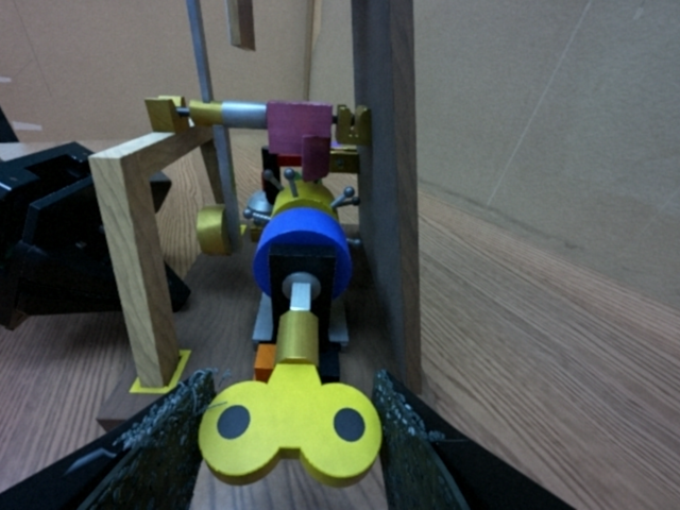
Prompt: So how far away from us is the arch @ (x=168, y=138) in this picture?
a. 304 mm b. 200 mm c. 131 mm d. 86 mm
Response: c

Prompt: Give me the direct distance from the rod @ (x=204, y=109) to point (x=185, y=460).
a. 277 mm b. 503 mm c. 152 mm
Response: c

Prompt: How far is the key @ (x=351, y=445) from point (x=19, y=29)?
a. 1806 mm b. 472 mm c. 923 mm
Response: c

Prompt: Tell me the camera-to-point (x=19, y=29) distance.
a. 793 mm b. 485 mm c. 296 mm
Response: b

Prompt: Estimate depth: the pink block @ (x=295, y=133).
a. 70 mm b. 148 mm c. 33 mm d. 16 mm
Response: b

